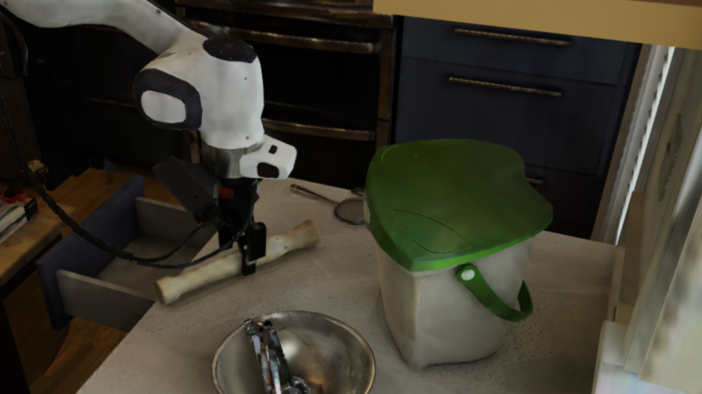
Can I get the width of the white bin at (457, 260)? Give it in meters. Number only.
0.198
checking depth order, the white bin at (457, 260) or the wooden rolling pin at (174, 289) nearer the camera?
white bin
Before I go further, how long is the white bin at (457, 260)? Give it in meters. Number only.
0.304
